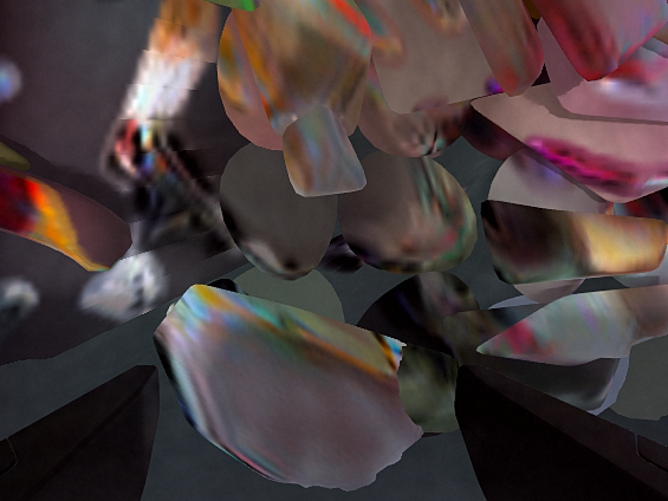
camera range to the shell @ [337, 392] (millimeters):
108
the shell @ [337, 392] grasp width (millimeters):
33
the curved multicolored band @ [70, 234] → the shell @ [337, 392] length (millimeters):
57
